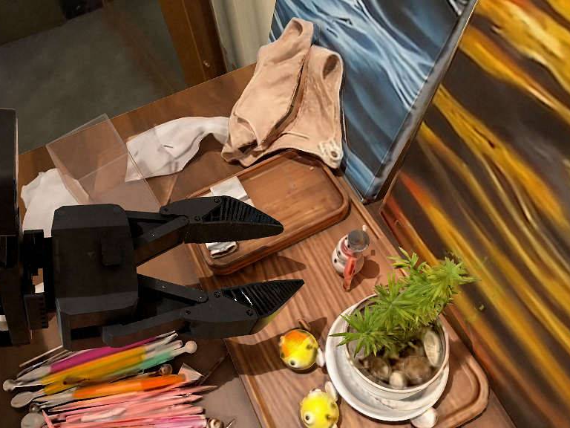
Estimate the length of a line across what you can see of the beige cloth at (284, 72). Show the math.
Physical size ≈ 12.3 cm
Edge pixels: (282, 148), (286, 26)
Apparent size = √((286 - 282)² + (148 - 26)²) = 122 px
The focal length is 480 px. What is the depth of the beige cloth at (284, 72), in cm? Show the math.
Depth = focal length · physical size / apparent size = 480 · 12.3 / 122 = 48.4 cm
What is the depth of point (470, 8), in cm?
31.7
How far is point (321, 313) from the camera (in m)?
0.42
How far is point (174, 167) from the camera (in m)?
0.54
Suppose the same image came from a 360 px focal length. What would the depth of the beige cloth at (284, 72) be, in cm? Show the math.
Depth = focal length · physical size / apparent size = 360 · 12.3 / 122 = 36.3 cm
